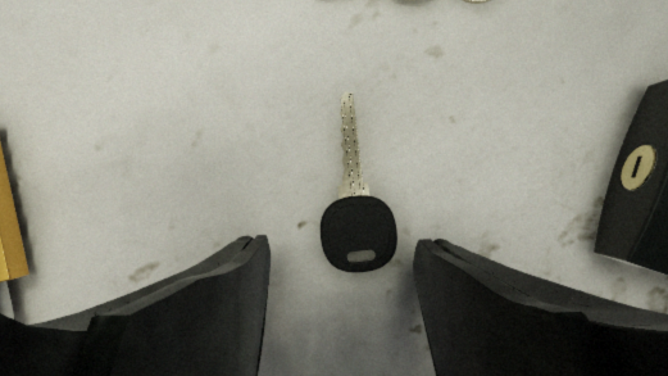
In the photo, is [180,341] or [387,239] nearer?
[180,341]

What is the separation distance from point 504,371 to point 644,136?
0.334 ft

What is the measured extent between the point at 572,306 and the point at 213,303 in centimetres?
5.5

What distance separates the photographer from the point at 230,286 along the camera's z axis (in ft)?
0.26

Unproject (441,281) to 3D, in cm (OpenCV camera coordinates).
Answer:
(2.5, 2.2, 10.7)

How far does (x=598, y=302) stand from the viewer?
7.3 centimetres

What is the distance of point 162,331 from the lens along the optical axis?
5.2 cm

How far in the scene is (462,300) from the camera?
0.308ft

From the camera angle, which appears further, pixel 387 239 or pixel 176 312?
pixel 387 239

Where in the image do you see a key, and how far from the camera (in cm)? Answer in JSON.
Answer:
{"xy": [342, 232], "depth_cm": 14.7}

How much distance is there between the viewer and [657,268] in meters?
0.13

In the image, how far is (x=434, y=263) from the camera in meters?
0.11

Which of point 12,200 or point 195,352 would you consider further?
point 12,200

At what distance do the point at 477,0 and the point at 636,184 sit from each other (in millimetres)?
74

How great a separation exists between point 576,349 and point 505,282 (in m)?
0.03

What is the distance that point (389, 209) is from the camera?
147 millimetres

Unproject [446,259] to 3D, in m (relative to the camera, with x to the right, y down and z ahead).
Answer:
(0.025, 0.016, 0.104)

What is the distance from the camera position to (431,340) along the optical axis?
0.12 metres
